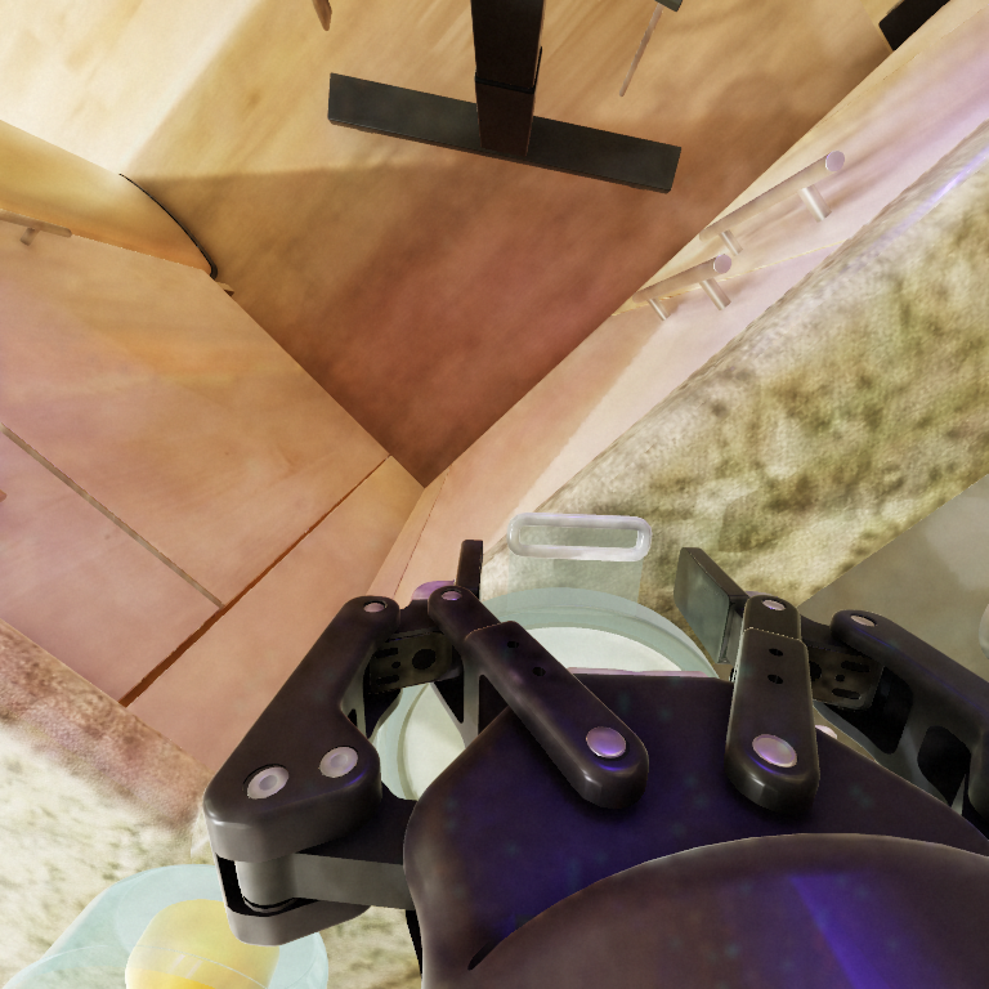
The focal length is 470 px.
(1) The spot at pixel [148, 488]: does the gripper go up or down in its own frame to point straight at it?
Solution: down
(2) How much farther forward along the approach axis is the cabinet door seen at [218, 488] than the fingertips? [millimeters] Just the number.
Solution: 287
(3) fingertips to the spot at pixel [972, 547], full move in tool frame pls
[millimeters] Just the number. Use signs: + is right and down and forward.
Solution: [323, 67, 166]
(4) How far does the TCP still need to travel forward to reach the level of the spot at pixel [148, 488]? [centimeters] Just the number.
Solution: 22.1
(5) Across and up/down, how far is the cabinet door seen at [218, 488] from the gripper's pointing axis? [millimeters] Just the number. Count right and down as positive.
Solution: [-311, 59]
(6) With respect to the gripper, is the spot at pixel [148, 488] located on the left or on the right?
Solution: left
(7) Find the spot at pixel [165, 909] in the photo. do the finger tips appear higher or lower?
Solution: Higher
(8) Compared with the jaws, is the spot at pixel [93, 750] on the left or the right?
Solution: left
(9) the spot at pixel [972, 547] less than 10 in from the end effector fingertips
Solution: No
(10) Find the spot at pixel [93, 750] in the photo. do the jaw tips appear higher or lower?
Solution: Higher
